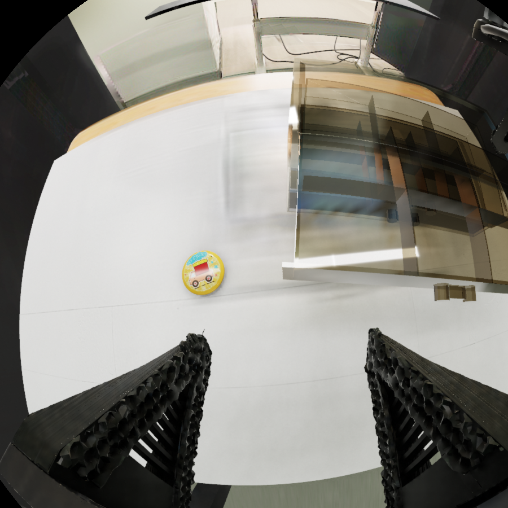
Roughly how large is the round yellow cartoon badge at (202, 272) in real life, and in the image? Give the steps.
Actual size ~ 4.3 cm
Edge pixels: (187, 288), (219, 256)
Apparent size = sqrt((219 - 187)**2 + (288 - 256)**2) = 45 px
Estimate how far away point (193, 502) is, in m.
0.228
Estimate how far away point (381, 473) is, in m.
0.063
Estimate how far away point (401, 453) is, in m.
0.060
